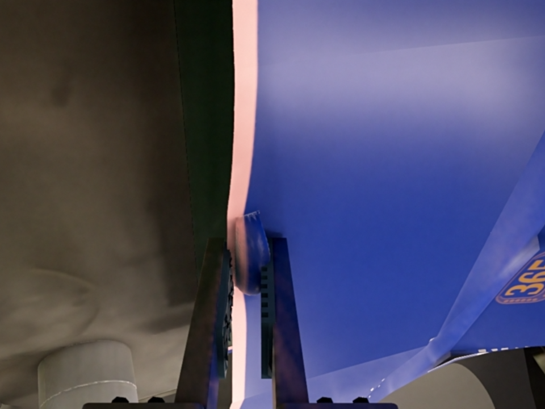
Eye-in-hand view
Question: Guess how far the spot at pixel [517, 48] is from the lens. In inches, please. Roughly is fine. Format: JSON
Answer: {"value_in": 6}

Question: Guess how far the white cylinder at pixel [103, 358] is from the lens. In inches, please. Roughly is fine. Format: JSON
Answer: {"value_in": 20}

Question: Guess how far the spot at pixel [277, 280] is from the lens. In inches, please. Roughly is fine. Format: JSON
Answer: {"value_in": 6}

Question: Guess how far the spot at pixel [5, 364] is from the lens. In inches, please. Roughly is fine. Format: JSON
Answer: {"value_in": 20}

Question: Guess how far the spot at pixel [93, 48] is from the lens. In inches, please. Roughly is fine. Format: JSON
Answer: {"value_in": 10}

